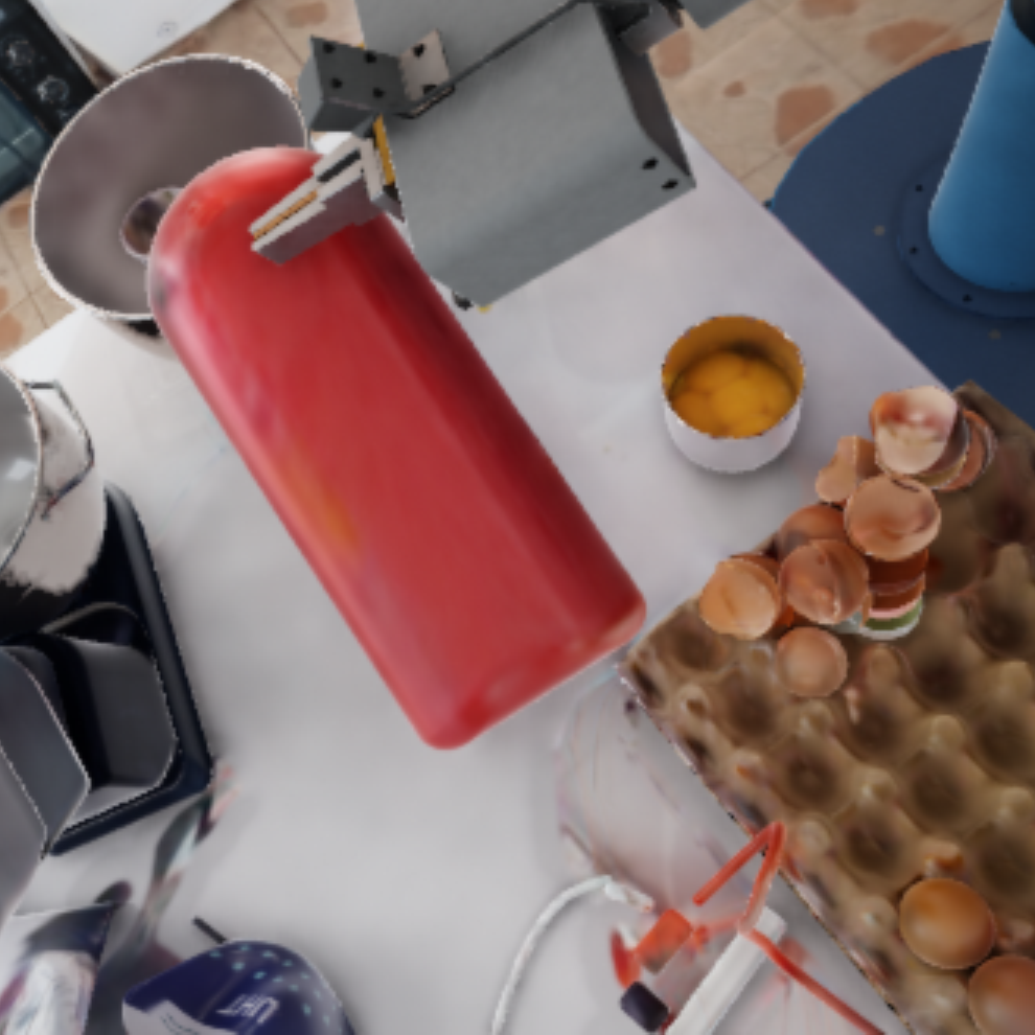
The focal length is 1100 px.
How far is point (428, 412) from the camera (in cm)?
47.7
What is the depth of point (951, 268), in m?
1.293
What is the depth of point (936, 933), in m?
0.568
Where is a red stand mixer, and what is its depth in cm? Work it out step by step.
Pixel: (506, 594)
Edges: (210, 166), (547, 692)
Size in the image = sqrt((547 - 210)^2 + (692 - 166)^2) = 625 px
Physical size ≈ 27.5 cm
Depth = focal length * physical size / size in the image = 1100 * 27.5 / 625 = 48.4 cm
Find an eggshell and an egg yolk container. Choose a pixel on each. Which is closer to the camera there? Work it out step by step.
Eggshell: at (748, 600), depth ≈ 66.8 cm
Egg yolk container: at (710, 409), depth ≈ 77.6 cm
Comparison: 66.8 < 77.6
Closer to the camera: eggshell
